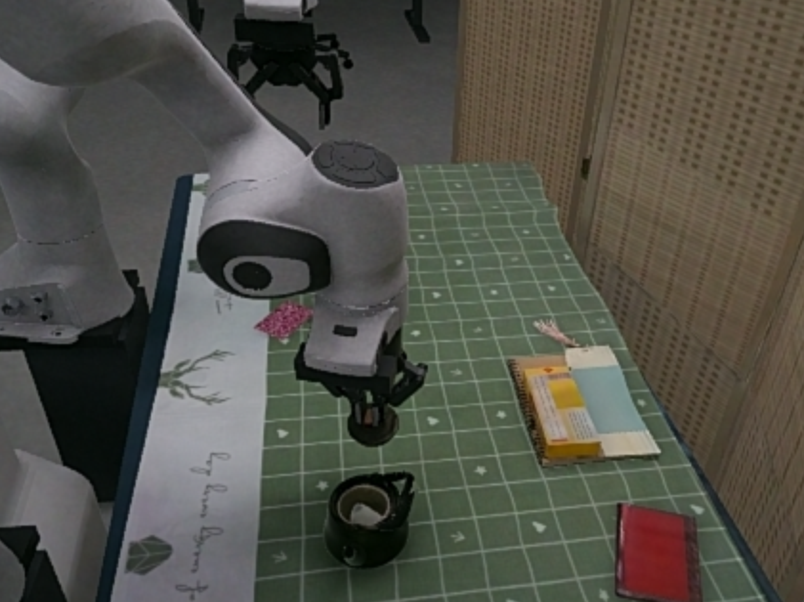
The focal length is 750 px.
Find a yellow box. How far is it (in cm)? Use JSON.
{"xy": [562, 432], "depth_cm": 95.6}
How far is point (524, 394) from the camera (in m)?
1.04
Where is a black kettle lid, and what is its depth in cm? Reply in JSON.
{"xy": [379, 432], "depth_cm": 85.0}
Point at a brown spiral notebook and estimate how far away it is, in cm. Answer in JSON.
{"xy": [520, 362], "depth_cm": 110.2}
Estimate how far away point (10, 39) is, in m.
0.47
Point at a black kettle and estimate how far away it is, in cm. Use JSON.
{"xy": [342, 543], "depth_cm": 79.5}
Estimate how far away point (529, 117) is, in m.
2.01
